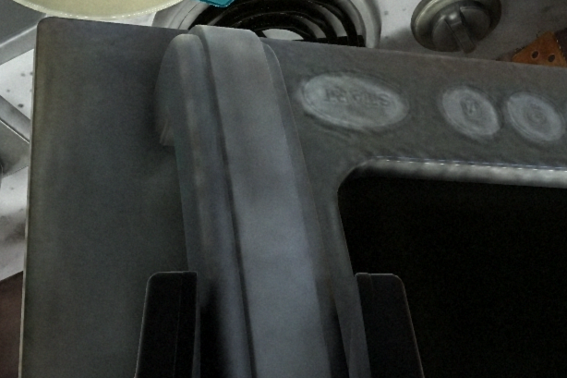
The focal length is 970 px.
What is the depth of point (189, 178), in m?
0.155
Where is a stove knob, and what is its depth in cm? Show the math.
Pixel: (463, 20)
Edges: (430, 22), (488, 29)
Size in pixels = sqrt((488 - 430)**2 + (29 - 22)**2) = 58 px
Real size ~ 3.5 cm
Distance = focal length * real size / size in pixels = 970 * 3.5 / 58 = 58.5 cm
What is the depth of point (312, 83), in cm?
21.2
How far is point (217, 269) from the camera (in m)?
0.136
